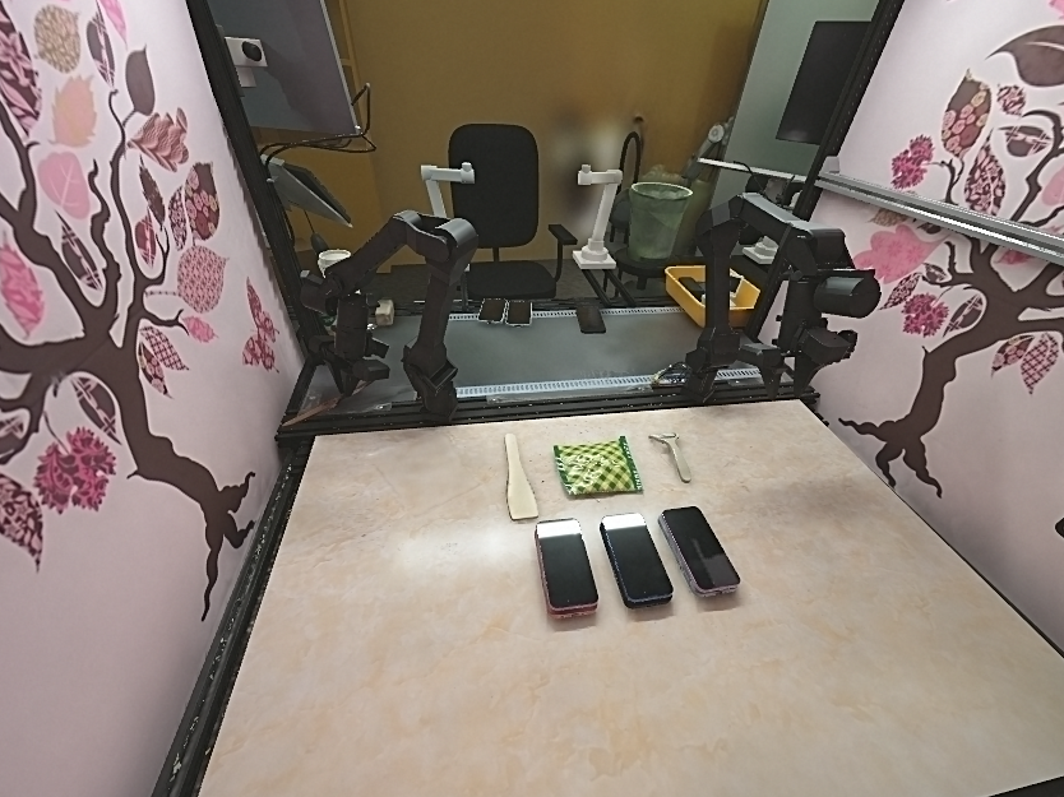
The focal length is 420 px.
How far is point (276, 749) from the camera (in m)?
0.466
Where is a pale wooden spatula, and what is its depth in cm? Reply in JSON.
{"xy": [524, 497], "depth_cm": 74.3}
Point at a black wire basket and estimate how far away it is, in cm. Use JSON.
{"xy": [1062, 532], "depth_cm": 33.9}
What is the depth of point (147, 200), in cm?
53.1
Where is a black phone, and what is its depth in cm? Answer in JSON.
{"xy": [639, 545], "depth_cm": 65.9}
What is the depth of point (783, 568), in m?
0.670
